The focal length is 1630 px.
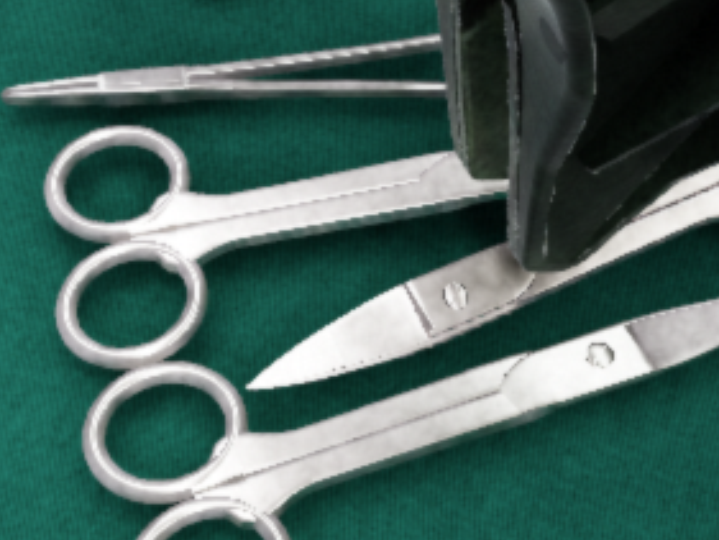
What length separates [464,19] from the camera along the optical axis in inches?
10.25

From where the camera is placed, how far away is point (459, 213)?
1.058ft

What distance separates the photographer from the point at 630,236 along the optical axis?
304 mm

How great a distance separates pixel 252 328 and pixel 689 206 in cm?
8.6

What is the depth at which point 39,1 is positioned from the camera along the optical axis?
1.172 ft

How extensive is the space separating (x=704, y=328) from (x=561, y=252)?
0.114ft

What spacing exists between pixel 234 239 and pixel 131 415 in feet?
0.126

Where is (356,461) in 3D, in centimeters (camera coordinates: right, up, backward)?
(0.0, -3.3, -28.5)

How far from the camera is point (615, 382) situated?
0.956 feet

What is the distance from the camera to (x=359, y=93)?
1.095ft

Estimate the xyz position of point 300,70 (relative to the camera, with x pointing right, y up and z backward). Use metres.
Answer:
(-0.012, 0.042, -0.339)

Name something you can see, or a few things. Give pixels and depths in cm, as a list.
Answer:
- silver surgical instrument (351, 346): 29.8 cm
- silver scissors (182, 239): 31.1 cm

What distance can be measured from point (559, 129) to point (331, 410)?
84mm

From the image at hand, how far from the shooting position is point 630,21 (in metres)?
0.209

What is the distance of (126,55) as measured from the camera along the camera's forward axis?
348mm
